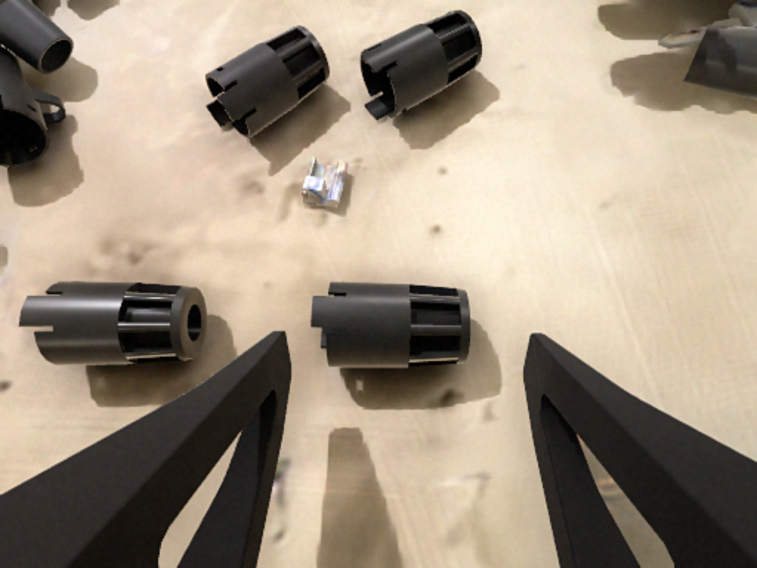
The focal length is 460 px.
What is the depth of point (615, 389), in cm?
8.0
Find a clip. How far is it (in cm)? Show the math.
Position in the image: (327, 193)
Edge pixels: (306, 177), (342, 186)
Size in pixels = √((342 - 306)² + (186 - 177)²) = 37 px
Real size ≈ 1.3 cm
Distance = focal length · real size / size in pixels = 460 · 1.3 / 37 = 16.2 cm
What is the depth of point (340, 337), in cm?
12.2
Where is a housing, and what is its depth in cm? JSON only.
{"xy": [244, 89], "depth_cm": 15.5}
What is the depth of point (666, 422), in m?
0.07
